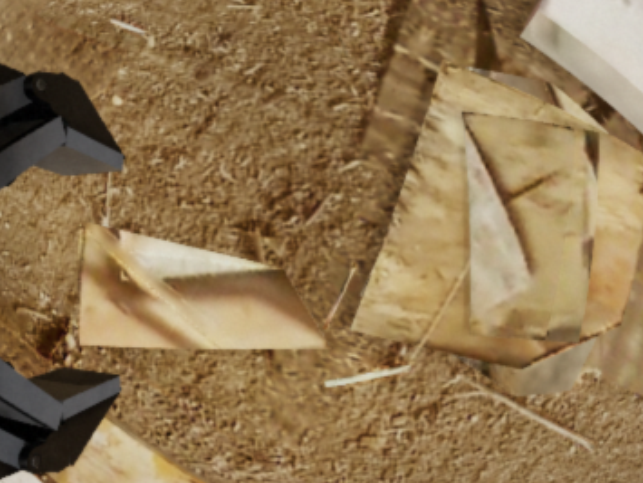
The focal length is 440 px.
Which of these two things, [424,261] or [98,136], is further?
[424,261]

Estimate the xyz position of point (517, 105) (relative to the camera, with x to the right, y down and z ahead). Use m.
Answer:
(0.101, -0.070, 0.203)

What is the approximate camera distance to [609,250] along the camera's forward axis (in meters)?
0.196

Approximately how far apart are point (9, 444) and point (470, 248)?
0.196 meters

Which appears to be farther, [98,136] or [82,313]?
[82,313]

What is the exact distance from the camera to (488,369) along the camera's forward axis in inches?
7.80

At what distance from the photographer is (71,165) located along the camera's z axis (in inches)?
5.21

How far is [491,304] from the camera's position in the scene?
194 millimetres

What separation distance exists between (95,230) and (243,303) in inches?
3.54

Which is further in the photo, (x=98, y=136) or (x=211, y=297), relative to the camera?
(x=211, y=297)

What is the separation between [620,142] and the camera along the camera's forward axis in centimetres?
19.9

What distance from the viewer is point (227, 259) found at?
0.676 feet

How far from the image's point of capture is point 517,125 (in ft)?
0.655

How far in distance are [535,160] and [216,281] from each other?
168 millimetres

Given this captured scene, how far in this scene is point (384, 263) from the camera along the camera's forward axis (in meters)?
0.201

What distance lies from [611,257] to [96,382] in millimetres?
241

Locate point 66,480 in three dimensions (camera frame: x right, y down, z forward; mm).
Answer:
(-149, 143, 201)

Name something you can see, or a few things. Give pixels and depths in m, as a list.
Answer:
- whitish-grey slab [636, 9]: 0.182 m
- wood scrap [243, 293]: 0.205 m
